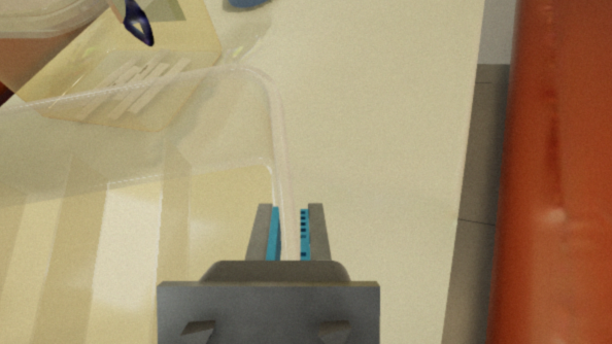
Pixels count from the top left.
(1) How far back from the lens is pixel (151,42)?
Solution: About 30.8 cm
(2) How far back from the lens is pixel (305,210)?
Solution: About 14.5 cm
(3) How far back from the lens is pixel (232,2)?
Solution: About 51.4 cm
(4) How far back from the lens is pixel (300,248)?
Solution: About 12.2 cm
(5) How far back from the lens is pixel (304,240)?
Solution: About 12.7 cm
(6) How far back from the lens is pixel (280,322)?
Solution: About 4.3 cm
